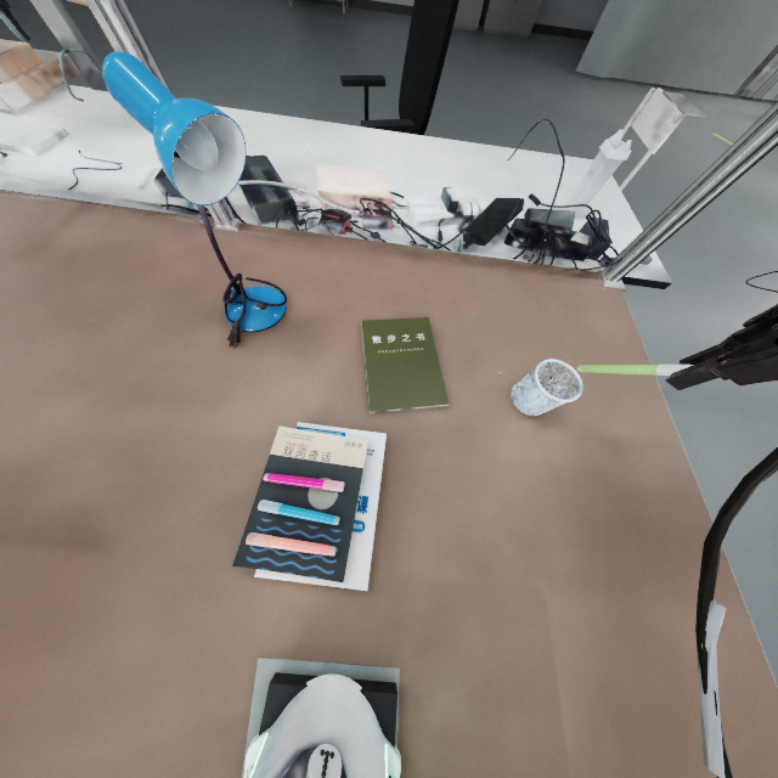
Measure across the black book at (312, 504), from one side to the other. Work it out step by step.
True span ≈ 16.2 cm
Edges: (256, 495), (356, 512)
Span in pixels = √((356 − 256)² + (512 − 495)²) = 101 px
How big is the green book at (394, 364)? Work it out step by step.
True span ≈ 17.3 cm
Edges: (364, 367), (438, 360)
Span in pixels = √((438 − 364)² + (367 − 360)²) = 74 px
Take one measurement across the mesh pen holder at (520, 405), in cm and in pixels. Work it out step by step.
True span ≈ 9.1 cm
Edges: (536, 366), (554, 408)
Span in pixels = √((554 − 536)² + (408 − 366)²) = 46 px
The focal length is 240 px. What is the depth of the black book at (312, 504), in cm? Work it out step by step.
Distance = focal length × true span ÷ span in pixels = 240 × 16.2 ÷ 101 = 38.5 cm
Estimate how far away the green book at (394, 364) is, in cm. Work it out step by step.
Distance = focal length × true span ÷ span in pixels = 240 × 17.3 ÷ 74 = 56.1 cm
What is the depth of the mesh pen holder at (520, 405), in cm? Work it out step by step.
Distance = focal length × true span ÷ span in pixels = 240 × 9.1 ÷ 46 = 47.5 cm
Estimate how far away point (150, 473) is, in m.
0.429
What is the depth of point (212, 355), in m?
0.534
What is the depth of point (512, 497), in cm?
45.0
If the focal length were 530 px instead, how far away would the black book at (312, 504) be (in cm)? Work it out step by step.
Distance = focal length × true span ÷ span in pixels = 530 × 16.2 ÷ 101 = 85.0 cm
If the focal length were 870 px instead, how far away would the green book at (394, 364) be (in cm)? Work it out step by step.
Distance = focal length × true span ÷ span in pixels = 870 × 17.3 ÷ 74 = 203.4 cm
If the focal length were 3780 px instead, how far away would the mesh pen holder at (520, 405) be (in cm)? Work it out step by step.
Distance = focal length × true span ÷ span in pixels = 3780 × 9.1 ÷ 46 = 747.8 cm
